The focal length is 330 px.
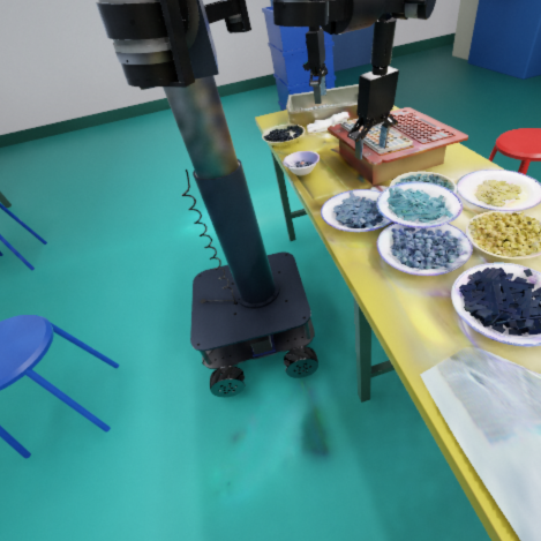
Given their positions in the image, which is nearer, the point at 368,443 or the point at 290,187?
the point at 368,443

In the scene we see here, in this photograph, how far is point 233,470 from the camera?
120.1 centimetres

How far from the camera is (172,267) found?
7.206 ft

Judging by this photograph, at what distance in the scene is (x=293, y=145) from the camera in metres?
1.374

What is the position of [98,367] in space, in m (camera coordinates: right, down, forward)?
(-0.830, 0.482, 1.706)

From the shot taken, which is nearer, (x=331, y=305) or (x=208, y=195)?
(x=208, y=195)

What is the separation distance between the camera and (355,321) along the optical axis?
3.196 ft

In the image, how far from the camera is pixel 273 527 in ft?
3.413

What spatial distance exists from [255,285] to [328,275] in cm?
64.7

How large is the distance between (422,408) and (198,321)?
104.8 centimetres

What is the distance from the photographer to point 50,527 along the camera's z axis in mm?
1208

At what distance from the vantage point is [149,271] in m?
2.209

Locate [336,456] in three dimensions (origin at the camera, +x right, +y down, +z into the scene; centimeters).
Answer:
(24.0, 67.4, 115.0)

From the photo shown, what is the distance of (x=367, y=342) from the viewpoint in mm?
1009

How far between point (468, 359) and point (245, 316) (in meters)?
0.944

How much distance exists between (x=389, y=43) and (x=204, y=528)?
148.2 centimetres

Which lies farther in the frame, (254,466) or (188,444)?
(188,444)
